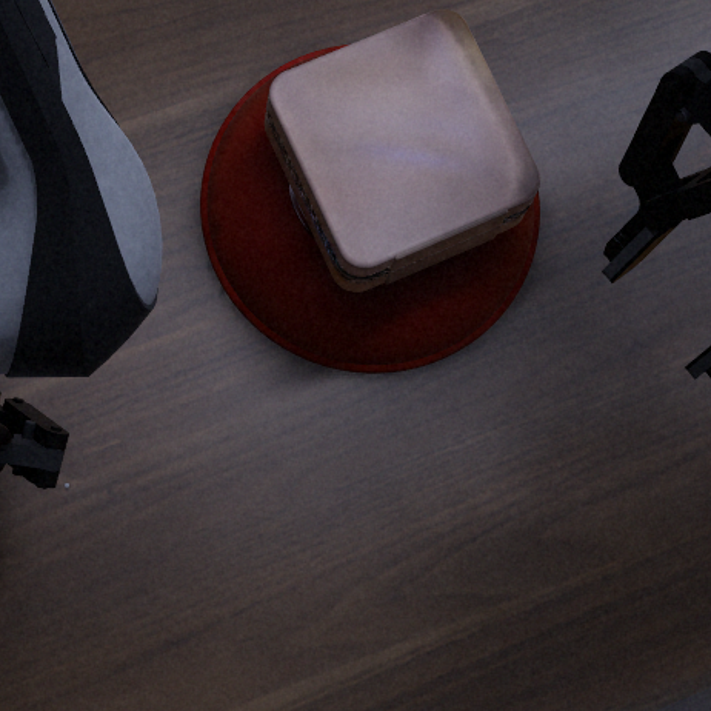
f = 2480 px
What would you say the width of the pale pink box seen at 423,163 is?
roughly 10.5 centimetres
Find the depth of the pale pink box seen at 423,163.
roughly 110.2 centimetres
